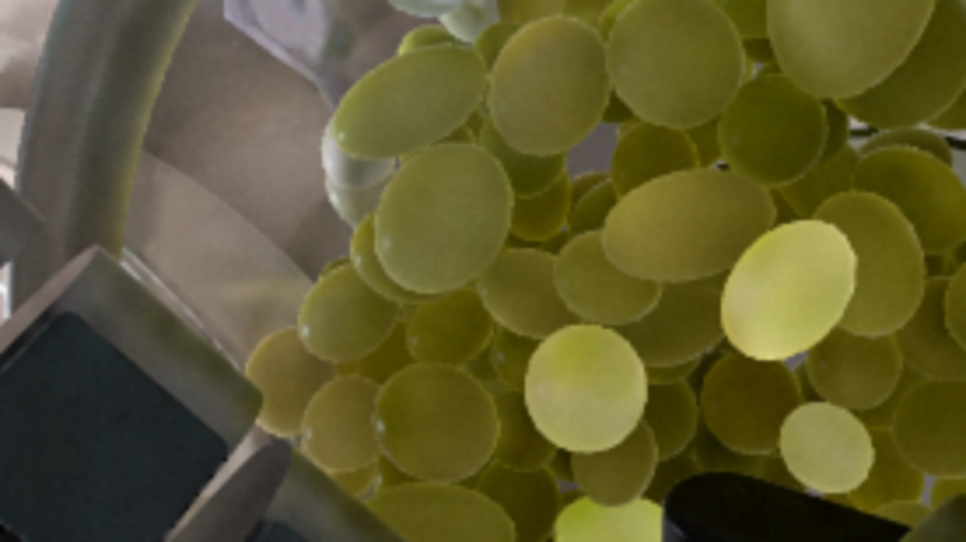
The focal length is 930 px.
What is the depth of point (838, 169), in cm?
14.7
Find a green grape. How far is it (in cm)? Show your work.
Pixel: (596, 375)
Opposite edges: (586, 326), (586, 451)
Apparent size = 451 - 326 = 125 px
Physical size ≈ 1.9 cm
Distance = focal length * physical size / apparent size = 930 * 1.9 / 125 = 14.1 cm
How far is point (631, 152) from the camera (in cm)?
13.9
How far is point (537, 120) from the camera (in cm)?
12.8
